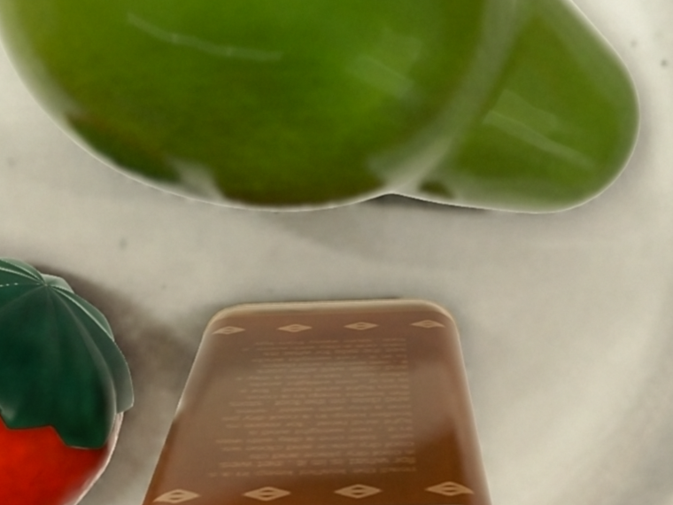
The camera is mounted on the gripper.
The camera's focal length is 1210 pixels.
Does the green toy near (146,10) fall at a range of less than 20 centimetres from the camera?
Yes
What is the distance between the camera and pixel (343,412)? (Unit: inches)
6.3 inches
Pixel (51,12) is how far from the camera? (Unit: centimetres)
13.6 centimetres
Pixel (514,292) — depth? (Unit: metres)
0.208 metres
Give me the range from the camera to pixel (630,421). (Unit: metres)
0.213 metres
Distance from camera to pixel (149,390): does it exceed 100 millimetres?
Yes
